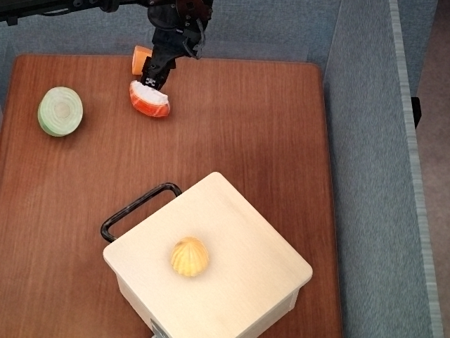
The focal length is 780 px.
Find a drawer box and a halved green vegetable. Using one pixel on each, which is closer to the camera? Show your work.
Drawer box: pixel (261, 270), depth: about 74.3 cm
Halved green vegetable: pixel (51, 115), depth: about 90.6 cm
Compare the depths: 74.3 < 90.6
Answer: drawer box
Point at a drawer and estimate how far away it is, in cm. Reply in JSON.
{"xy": [139, 200], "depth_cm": 84.8}
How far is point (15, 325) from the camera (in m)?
0.812
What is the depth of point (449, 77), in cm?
184.3
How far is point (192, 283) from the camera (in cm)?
73.4
